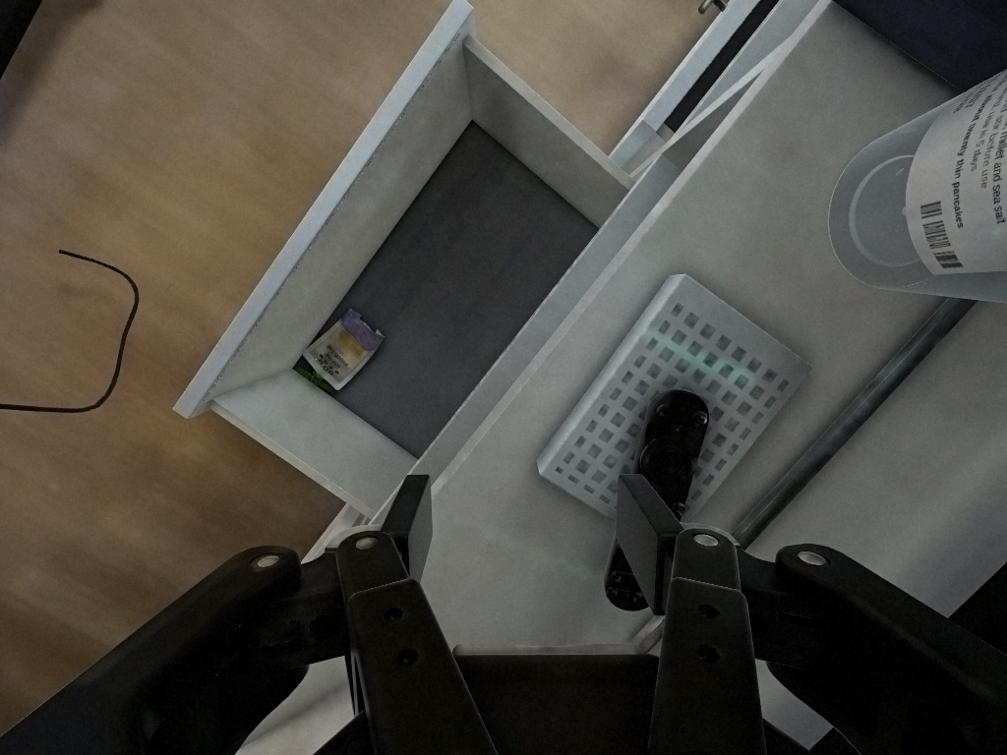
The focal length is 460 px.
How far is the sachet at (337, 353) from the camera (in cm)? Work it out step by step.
True size ≈ 12.8 cm
Opposite edges: (310, 381), (366, 325)
Apparent size = sqrt((366 - 310)^2 + (381 - 325)^2) = 79 px
Depth = focal length * true size / apparent size = 460 * 12.8 / 79 = 74.5 cm
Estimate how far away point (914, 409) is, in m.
0.269
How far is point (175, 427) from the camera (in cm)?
86.4
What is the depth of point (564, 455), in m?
0.247
